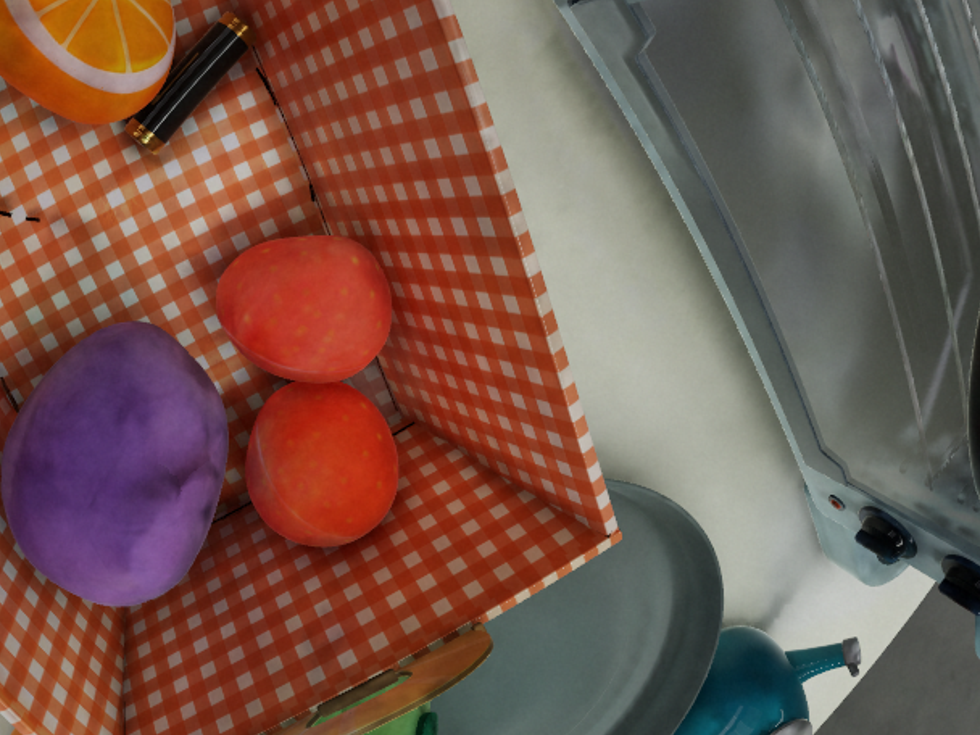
the red fruit plushie near <334, 310> physical width ... 2.1 inches
the battery near <182, 99> compared to the teal kettle near <737, 708>, nearer ... the battery
